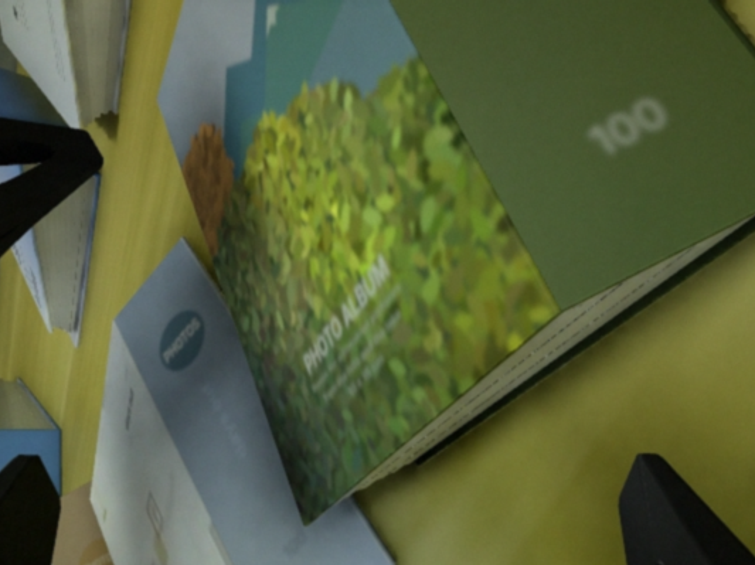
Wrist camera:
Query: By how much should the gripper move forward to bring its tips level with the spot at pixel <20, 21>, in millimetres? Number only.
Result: 369
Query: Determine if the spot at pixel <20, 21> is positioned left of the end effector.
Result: Yep.
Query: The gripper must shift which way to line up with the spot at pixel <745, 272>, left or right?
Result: right
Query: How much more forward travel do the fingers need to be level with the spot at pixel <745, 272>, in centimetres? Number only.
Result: 4
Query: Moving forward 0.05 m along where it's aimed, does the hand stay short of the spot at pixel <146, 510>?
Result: Yep.
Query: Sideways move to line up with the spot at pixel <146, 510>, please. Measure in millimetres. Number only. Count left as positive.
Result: 91
